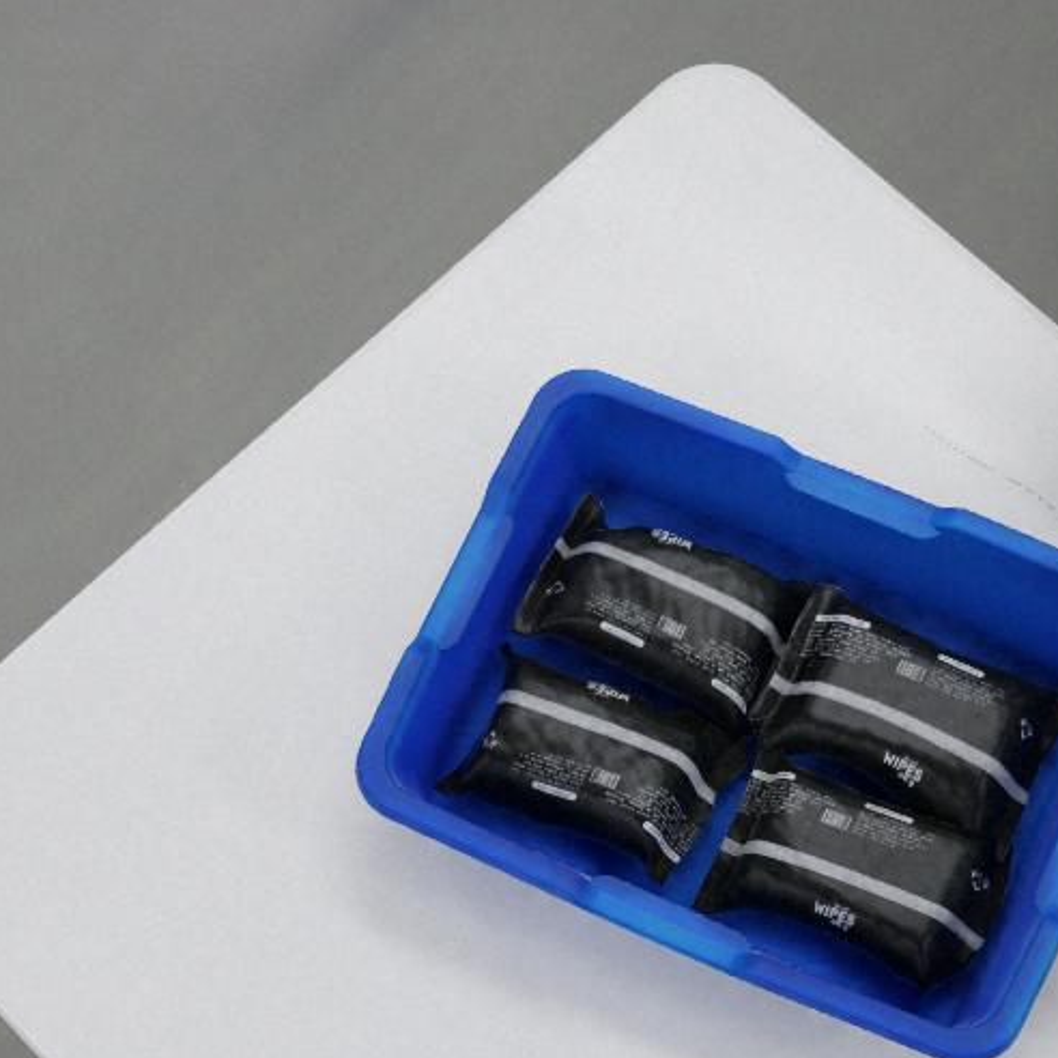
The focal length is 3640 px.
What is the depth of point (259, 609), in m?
1.764
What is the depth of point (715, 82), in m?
1.843
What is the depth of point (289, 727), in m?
1.742
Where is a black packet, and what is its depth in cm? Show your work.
Position in the image: (818, 697)
Edges: (780, 659), (1034, 778)
Apparent span = √((1034 − 780)² + (778 − 659)²) = 280 px
Real span ≈ 12.9 cm
Depth = focal length × real span / apparent span = 3640 × 12.9 / 280 = 167.7 cm
